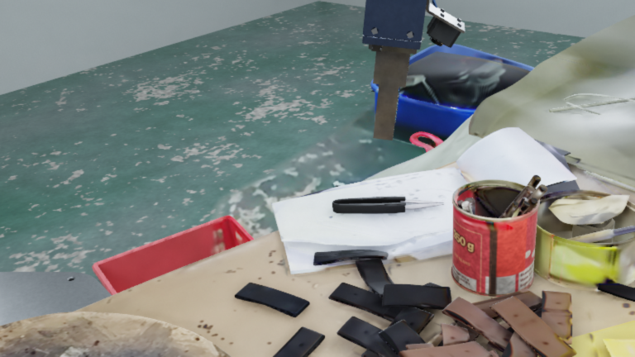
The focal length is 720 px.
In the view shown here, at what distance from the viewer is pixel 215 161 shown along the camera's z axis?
8.322ft

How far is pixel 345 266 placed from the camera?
60.4 cm

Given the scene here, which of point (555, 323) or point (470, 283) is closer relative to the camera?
point (555, 323)

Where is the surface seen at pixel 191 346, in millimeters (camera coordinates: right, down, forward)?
(-89, 118, 504)

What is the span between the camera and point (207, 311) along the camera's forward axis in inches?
22.21

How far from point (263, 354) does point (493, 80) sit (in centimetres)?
205.8

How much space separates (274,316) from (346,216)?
6.07 inches

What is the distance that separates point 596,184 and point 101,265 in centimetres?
132.3

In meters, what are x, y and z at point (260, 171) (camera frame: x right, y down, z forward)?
(-0.195, -0.024, 2.435)

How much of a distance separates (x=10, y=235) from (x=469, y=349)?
1973 millimetres

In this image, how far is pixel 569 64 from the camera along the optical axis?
94.7 cm

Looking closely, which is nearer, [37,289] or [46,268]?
[37,289]

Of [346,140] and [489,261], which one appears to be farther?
[346,140]

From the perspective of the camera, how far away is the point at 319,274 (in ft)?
1.968

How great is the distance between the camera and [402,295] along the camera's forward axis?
0.528 metres

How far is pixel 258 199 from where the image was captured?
224.9 centimetres

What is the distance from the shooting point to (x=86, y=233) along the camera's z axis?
2.132 m
